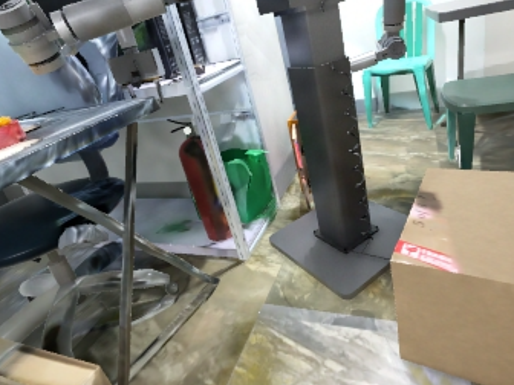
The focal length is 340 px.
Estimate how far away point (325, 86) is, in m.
1.092
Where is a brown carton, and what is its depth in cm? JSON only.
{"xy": [493, 251], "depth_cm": 75.9}
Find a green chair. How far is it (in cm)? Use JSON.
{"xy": [461, 113], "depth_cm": 134.3}
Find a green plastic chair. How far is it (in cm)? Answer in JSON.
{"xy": [416, 67], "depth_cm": 211.2}
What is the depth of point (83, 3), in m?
0.763
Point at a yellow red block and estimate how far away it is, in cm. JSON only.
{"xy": [2, 129], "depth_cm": 74.6}
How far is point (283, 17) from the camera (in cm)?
109.8
